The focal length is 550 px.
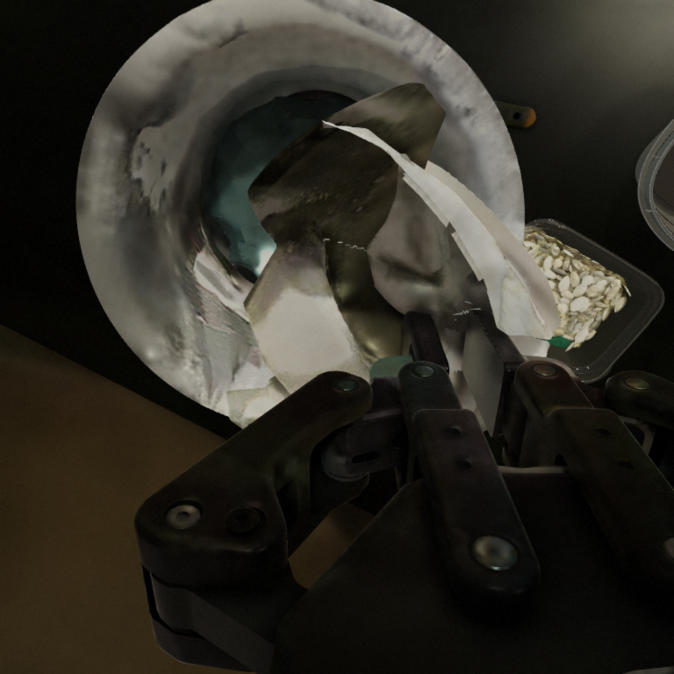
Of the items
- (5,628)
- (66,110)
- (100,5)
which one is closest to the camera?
(5,628)

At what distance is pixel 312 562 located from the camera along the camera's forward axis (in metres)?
0.663

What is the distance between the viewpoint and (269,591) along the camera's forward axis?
8.2 centimetres

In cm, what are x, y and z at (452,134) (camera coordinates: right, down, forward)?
(7.2, -12.6, 34.3)

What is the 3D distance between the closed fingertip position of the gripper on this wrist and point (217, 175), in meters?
0.339

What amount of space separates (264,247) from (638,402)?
391mm

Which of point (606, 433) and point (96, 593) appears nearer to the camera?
point (606, 433)

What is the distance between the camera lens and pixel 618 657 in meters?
0.066

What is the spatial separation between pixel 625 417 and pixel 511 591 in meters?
0.067

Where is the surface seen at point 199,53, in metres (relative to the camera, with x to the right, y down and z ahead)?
(-0.077, -0.160, 0.311)

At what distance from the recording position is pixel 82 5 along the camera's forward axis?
535 mm

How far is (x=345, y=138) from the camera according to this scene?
11.5 cm

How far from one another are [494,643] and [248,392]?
0.494 ft

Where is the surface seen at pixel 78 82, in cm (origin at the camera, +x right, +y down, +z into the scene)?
(-26.3, -26.0, 56.4)

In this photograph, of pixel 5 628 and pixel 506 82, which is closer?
pixel 5 628

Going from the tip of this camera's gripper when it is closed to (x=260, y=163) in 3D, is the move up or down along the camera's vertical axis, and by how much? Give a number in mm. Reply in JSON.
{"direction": "up", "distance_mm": 139}

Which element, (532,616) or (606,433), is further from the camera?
(606,433)

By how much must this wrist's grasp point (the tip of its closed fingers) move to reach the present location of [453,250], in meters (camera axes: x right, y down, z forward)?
(0.006, -0.030, 0.017)

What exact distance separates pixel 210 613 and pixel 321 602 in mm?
19

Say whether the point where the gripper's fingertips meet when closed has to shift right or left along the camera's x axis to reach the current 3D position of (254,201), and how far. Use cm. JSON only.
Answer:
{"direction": "left", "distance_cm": 5.3}

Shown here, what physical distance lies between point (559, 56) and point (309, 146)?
1.776 feet

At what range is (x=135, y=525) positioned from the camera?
8.4 centimetres

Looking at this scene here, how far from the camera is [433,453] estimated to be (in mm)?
91

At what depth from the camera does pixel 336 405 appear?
11.3 cm

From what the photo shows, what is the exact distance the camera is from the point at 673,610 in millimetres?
70

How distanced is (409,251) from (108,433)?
59.1 centimetres

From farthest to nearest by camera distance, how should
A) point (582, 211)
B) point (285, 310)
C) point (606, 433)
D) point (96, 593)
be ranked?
point (582, 211), point (96, 593), point (285, 310), point (606, 433)
